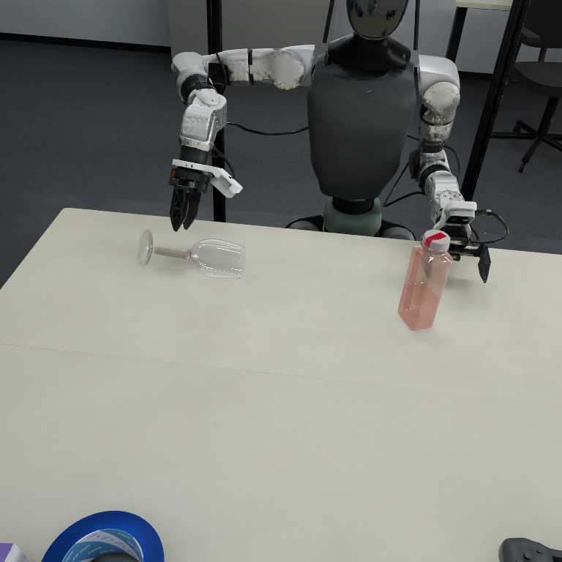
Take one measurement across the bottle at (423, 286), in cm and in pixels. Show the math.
Real span ~ 6.2 cm
Opposite edges: (404, 282), (442, 291)
Apparent span = sqrt((442 - 404)**2 + (291 - 282)**2) = 39 px
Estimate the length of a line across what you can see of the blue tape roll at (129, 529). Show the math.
Real span ~ 10.0 cm
Opposite edges: (58, 536), (158, 536)
Apparent span = 158 - 58 = 100 px
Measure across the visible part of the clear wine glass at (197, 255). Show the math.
Real span ~ 18.8 cm
Opposite edges: (137, 247), (244, 262)
Apparent span = sqrt((244 - 137)**2 + (262 - 247)**2) = 108 px
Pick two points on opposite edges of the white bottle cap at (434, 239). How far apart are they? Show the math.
Real span ~ 3.8 cm
Opposite edges: (423, 236), (449, 243)
Apparent span = sqrt((449 - 423)**2 + (243 - 236)**2) = 27 px
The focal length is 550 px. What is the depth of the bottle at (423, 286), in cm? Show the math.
Distance from the camera = focal length * real span / apparent span = 550 * 6.2 / 39 = 87.4 cm
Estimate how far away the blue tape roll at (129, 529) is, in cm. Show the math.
Distance from the camera = focal length * real span / apparent span = 550 * 10.0 / 100 = 55.0 cm
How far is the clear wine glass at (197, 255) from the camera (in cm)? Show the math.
Distance from the camera = focal length * real span / apparent span = 550 * 18.8 / 108 = 95.7 cm
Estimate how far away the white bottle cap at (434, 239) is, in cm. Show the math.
Distance from the camera = focal length * real span / apparent span = 550 * 3.8 / 27 = 77.4 cm
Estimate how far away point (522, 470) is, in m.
0.692
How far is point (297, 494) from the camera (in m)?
0.653
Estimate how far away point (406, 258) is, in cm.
105.0
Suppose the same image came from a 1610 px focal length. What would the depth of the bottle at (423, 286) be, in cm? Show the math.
Distance from the camera = focal length * real span / apparent span = 1610 * 6.2 / 39 = 255.9 cm
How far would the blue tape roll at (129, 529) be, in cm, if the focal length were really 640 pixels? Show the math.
Distance from the camera = focal length * real span / apparent span = 640 * 10.0 / 100 = 64.0 cm
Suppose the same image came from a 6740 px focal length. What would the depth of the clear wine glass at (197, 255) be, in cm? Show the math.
Distance from the camera = focal length * real span / apparent span = 6740 * 18.8 / 108 = 1173.3 cm
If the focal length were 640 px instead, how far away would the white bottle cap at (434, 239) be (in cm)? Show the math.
Distance from the camera = focal length * real span / apparent span = 640 * 3.8 / 27 = 90.1 cm
